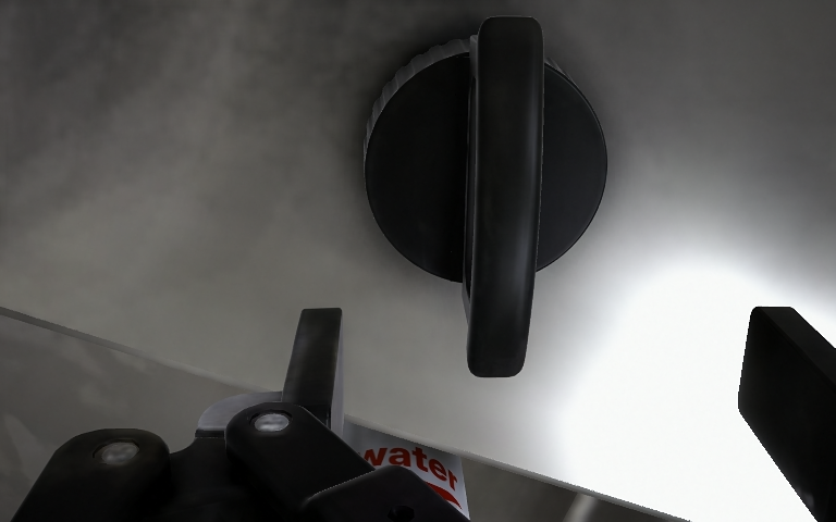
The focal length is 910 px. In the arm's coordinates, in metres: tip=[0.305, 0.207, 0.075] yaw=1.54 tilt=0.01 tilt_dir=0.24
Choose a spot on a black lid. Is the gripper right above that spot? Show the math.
Black lid: at (515, 158)
Going straight down, the gripper lands at: (506, 253)
Offset right in the picture ≈ 0.001 m
Offset up in the picture ≈ 0.023 m
Picture right, in the arm's axes = (cos(yaw), sin(yaw)) = (cos(1.54), sin(1.54)) = (0.031, 1.000)
Picture up, in the arm's axes = (-sin(yaw), cos(yaw)) = (-1.000, 0.031)
Move = offset right * picture right + offset up * picture up = 0.001 * (0.031, 1.000) + 0.023 * (-1.000, 0.031) = (-0.023, 0.002) m
New position = tip + move = (0.305, 0.207) + (-0.023, 0.002) = (0.282, 0.209) m
Distance to move = sqrt((-0.023)^2 + 0.002^2) = 0.023 m
Lined up (within 0.02 m)? 0.023 >= 0.02, so no
